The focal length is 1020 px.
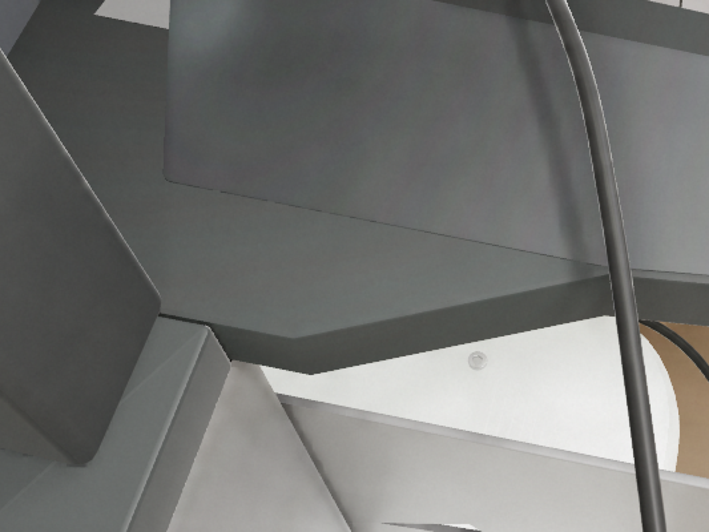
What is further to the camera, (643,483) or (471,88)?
(471,88)

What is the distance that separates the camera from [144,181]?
0.777 feet

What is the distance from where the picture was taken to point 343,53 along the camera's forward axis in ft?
0.811

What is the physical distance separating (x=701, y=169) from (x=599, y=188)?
32 mm

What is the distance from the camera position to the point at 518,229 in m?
0.212

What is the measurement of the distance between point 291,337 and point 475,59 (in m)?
0.081

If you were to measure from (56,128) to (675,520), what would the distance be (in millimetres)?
185

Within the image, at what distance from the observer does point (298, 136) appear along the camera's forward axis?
23.6cm

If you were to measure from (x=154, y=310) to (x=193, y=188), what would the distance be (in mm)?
35

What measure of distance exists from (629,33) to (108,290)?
0.132 metres

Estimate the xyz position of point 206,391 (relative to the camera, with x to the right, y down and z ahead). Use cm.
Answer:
(-3.1, 2.6, 21.6)

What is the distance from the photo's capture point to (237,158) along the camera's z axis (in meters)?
0.235

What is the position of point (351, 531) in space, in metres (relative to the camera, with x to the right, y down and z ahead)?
(-0.001, 0.094, 0.365)

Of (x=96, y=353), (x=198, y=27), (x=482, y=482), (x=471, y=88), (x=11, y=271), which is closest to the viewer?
(x=11, y=271)

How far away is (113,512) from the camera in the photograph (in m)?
0.194

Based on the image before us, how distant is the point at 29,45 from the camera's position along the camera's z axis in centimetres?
26.8

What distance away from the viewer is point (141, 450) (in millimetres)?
200

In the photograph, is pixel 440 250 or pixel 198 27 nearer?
pixel 440 250

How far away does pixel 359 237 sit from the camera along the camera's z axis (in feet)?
0.717

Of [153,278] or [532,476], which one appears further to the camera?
[532,476]

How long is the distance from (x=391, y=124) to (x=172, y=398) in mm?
79

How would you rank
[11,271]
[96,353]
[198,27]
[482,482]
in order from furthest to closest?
[482,482] > [198,27] > [96,353] > [11,271]

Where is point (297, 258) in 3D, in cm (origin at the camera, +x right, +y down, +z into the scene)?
(-1.2, -0.2, 21.8)
